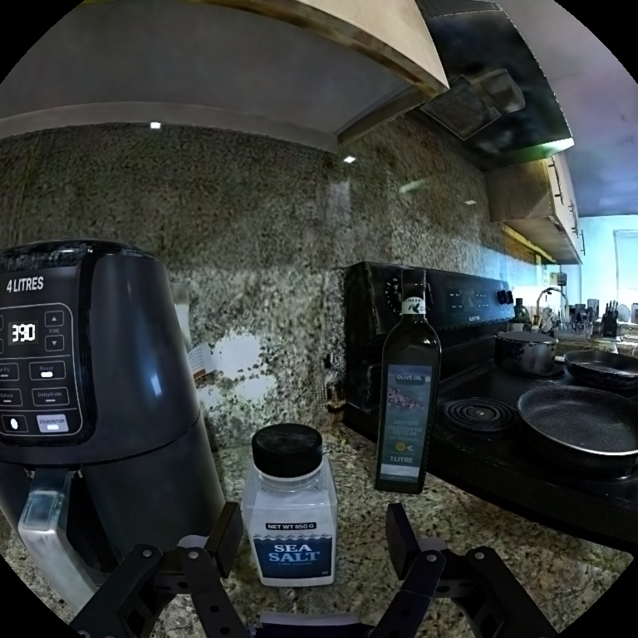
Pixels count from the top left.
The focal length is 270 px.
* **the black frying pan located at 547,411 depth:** 36.6 cm.
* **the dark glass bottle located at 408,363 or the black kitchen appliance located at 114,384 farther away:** The dark glass bottle.
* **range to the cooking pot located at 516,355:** 62.6 cm.
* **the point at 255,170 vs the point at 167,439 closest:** The point at 167,439.
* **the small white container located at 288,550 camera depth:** 16.5 cm.
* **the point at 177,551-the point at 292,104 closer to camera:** The point at 177,551.
